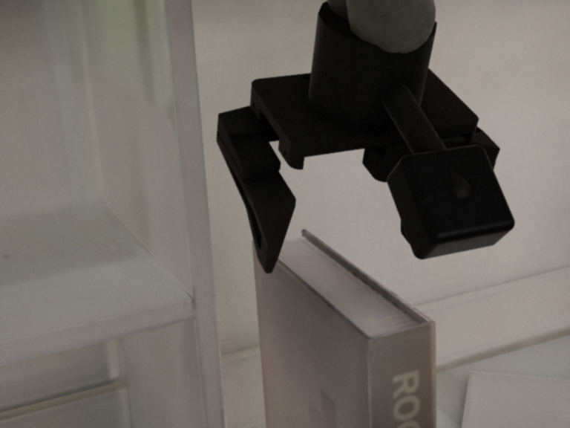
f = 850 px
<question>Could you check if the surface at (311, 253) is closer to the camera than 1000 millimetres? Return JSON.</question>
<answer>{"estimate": true}</answer>
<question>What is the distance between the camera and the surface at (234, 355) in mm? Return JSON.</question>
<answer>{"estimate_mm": 820}</answer>
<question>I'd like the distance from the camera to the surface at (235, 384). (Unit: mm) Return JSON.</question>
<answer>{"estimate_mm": 820}</answer>
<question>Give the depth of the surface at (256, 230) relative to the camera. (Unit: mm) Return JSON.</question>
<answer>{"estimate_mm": 466}</answer>
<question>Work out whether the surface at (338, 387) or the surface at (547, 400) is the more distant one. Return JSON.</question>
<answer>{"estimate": "surface at (547, 400)"}</answer>
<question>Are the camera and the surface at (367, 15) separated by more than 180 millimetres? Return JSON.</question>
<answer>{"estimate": true}</answer>
